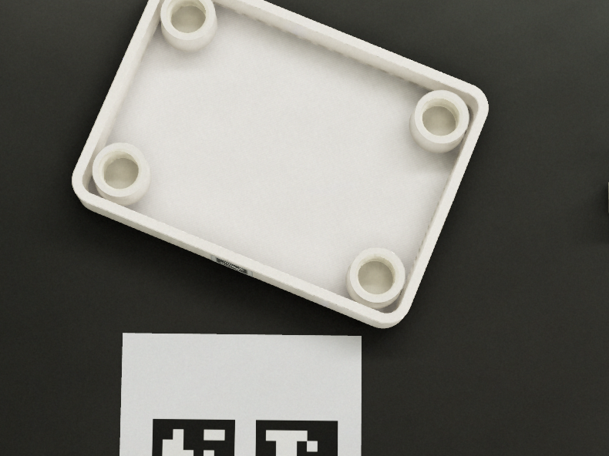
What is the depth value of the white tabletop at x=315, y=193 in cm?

Roughly 102.9 centimeters.

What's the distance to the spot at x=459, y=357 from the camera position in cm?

Looks like 102.5 centimeters.

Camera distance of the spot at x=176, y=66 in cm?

Roughly 103.8 centimeters from the viewpoint.

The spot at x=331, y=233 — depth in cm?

The camera is 102.6 centimeters from the spot at x=331, y=233.

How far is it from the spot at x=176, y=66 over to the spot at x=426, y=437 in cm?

Looks like 26.6 centimeters.

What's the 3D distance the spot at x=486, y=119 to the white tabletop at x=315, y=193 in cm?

About 11.4 centimeters.

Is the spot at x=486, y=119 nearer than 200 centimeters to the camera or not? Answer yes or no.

Yes.

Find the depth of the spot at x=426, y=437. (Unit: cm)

I'd say 101.7 centimeters.

